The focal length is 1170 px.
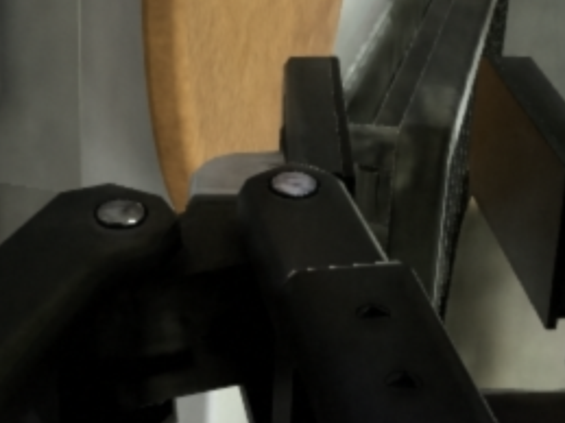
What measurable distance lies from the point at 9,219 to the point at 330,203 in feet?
0.817

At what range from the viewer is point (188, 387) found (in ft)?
0.420

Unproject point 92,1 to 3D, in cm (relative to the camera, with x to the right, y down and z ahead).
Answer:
(-4.6, -5.1, 27.7)

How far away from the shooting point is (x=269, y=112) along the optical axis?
29.3 cm

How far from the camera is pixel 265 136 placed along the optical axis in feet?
0.958

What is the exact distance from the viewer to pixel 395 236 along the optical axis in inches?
16.28

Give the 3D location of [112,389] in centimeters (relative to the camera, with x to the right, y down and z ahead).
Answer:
(-1.8, 1.9, 12.5)

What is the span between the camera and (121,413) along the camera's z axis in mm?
128

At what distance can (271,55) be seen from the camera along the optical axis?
0.286 meters

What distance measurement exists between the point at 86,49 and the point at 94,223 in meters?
0.171

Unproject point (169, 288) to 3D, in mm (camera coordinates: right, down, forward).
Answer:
(-12, 8, 121)

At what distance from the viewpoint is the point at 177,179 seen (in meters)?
0.238

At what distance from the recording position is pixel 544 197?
144mm

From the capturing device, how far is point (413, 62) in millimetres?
528
